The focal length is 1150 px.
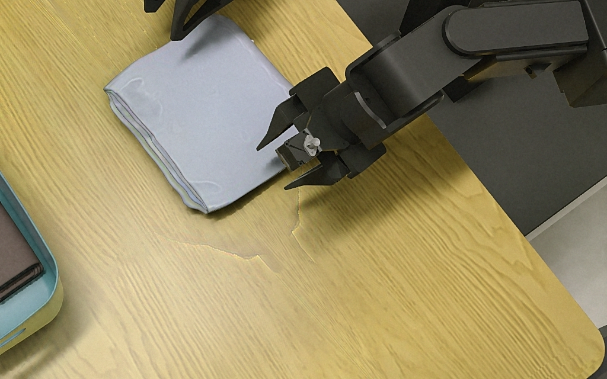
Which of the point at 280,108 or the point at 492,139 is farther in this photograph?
the point at 492,139

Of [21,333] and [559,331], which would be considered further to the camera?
[559,331]

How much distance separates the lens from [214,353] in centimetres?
116.1

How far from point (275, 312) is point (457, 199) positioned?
23.0 centimetres

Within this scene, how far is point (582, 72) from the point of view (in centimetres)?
110.4

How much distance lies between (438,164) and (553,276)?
0.17m

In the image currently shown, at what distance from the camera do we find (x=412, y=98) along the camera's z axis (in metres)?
1.02

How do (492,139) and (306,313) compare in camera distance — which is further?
(492,139)

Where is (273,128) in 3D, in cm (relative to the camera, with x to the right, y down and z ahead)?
(-2.9, -5.8, 110.7)

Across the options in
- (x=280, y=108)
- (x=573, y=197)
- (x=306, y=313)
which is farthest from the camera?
(x=573, y=197)

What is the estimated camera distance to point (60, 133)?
3.994 ft

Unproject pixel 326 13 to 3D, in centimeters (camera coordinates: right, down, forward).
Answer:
(2.5, -19.6, 128.3)

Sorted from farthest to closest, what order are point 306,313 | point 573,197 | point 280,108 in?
point 573,197, point 306,313, point 280,108

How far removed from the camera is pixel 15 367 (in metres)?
1.14

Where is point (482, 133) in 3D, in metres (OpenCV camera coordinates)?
(0.278, -0.087, 1.786)

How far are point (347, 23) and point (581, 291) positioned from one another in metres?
0.90

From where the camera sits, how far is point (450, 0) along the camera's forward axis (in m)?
1.66

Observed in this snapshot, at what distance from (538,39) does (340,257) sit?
1.011 feet

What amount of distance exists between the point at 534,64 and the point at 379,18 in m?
0.76

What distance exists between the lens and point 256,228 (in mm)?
1203

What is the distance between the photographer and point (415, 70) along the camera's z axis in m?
1.02

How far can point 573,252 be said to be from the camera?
2.00 m

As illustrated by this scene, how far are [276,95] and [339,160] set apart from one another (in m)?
0.15
